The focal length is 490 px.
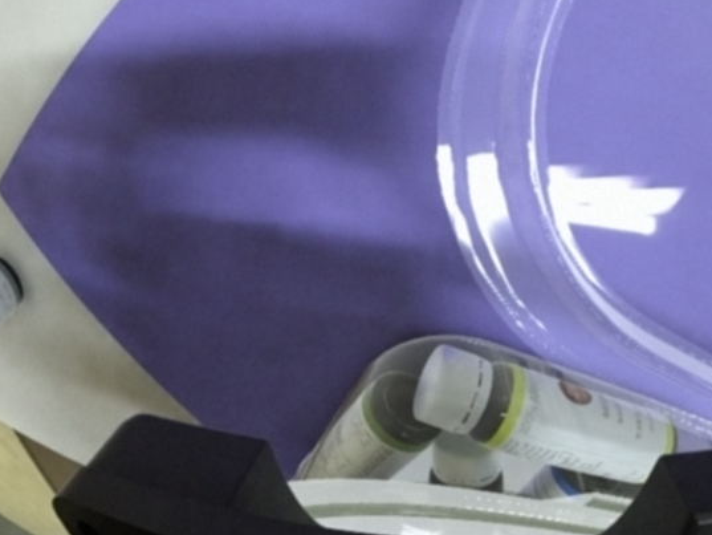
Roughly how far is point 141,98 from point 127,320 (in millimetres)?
80

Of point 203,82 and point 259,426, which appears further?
point 259,426

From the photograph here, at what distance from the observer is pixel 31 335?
7.45 inches

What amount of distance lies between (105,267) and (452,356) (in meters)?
0.113

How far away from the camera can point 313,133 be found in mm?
111

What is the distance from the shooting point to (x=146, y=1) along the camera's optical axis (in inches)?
3.98

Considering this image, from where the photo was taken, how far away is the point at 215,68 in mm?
107

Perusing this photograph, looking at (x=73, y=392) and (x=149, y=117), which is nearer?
(x=149, y=117)

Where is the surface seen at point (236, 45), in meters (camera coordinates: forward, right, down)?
(0.103, -0.029, -0.049)

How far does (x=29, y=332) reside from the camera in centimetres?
18.8

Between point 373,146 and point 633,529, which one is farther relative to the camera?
point 373,146

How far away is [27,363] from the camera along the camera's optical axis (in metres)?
0.204

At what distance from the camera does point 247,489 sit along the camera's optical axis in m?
0.048

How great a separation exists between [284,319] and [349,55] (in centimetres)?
7.7

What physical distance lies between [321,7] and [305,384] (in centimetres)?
11.2

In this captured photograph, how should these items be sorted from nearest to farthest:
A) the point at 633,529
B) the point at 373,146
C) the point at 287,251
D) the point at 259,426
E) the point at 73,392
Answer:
the point at 633,529, the point at 373,146, the point at 287,251, the point at 259,426, the point at 73,392

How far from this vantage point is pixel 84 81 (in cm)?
11.6

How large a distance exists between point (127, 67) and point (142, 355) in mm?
102

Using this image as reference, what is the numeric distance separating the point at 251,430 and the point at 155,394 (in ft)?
0.138

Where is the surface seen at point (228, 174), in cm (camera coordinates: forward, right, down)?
(12.1, -3.3, -2.3)

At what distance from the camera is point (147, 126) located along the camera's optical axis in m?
0.119

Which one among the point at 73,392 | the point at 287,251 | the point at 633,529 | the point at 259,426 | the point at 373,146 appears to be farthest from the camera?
the point at 73,392

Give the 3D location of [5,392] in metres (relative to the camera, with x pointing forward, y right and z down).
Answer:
(0.231, -0.203, 0.075)
